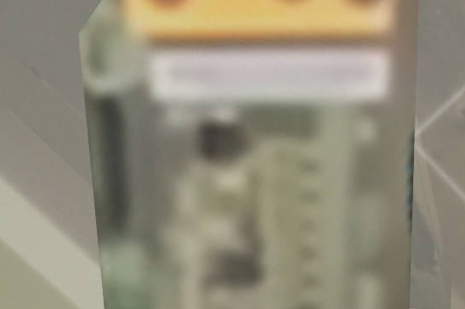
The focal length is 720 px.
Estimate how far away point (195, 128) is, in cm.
8.4
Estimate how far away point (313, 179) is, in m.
0.085
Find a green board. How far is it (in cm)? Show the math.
Pixel: (304, 103)
Edges: (100, 264), (410, 268)
Apparent size = sqrt((410 - 100)^2 + (268 - 264)^2) = 310 px
Physical size: about 3.8 cm
Distance = focal length * physical size / apparent size = 720 * 3.8 / 310 = 8.8 cm
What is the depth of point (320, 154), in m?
0.084
